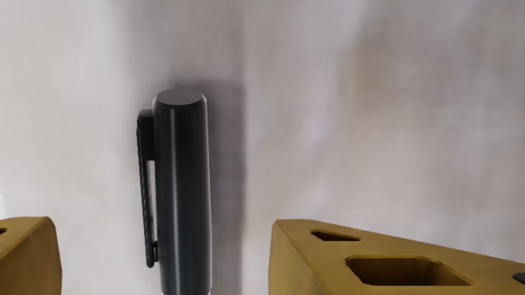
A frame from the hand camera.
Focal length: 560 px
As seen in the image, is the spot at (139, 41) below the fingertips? no
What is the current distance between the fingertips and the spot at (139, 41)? 4.0 centimetres
